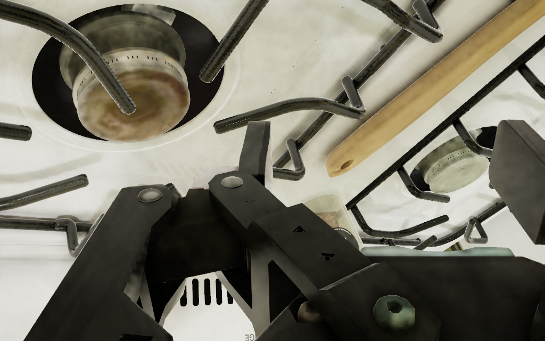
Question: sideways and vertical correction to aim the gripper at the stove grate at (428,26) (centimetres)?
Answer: Right: 3.7 cm, up: 1.7 cm.

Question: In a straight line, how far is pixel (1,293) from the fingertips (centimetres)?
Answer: 25.3 cm.

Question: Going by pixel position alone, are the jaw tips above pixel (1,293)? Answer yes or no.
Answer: Yes.

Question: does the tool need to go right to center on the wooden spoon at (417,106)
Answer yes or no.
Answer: Yes.

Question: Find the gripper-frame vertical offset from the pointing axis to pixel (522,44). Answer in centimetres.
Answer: Down: 1.1 cm.

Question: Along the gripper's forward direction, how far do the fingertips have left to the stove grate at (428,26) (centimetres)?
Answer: 9.0 cm.

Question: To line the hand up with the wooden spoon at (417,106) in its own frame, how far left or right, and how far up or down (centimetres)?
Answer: Right: 5.2 cm, down: 4.4 cm.

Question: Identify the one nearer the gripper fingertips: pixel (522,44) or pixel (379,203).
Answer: Pixel (522,44).

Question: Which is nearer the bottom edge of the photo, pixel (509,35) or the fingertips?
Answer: The fingertips.

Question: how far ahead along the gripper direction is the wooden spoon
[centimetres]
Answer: 14.5 cm.

